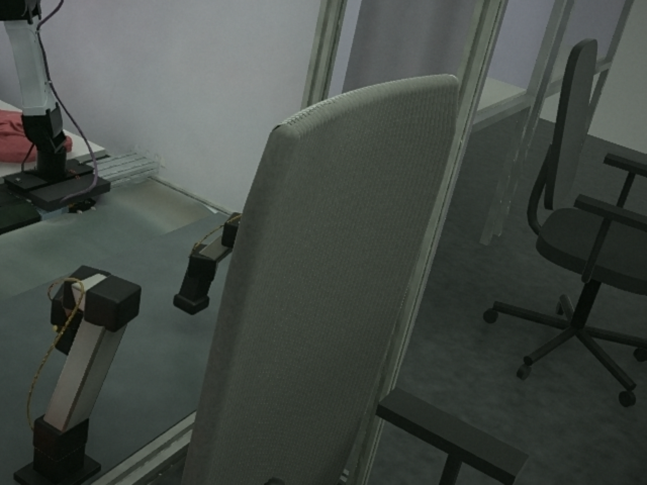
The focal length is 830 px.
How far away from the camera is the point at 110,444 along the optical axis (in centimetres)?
119.0

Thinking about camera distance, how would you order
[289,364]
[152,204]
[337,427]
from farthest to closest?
[152,204] → [337,427] → [289,364]

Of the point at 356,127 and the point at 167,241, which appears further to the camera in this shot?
the point at 167,241

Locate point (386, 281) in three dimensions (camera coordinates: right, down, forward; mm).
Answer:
(98, 60, 1291)

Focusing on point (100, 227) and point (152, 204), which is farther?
point (152, 204)

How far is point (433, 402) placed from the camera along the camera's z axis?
269.8 centimetres

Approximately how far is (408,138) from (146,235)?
81.6cm

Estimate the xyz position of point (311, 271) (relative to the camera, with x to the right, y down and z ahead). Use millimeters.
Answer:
(-15, 37, 1064)

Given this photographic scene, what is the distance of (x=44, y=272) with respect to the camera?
61.57 inches

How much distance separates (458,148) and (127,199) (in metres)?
0.769

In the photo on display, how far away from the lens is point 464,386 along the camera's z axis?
110.91 inches

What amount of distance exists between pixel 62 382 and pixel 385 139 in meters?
0.512

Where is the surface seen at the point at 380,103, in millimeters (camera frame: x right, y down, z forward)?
(70, -171, 1024)

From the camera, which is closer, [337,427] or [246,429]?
[246,429]

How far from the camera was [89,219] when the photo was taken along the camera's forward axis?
1.786 meters

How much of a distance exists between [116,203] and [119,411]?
73.0 cm

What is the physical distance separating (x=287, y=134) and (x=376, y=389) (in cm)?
116.8

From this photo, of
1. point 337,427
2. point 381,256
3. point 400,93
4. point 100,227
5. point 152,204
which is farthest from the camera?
point 152,204

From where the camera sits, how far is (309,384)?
4.107 ft

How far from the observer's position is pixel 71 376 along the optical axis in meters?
1.034

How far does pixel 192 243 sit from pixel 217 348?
0.913 metres

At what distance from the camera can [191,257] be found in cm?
142.4

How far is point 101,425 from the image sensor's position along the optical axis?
122.0cm
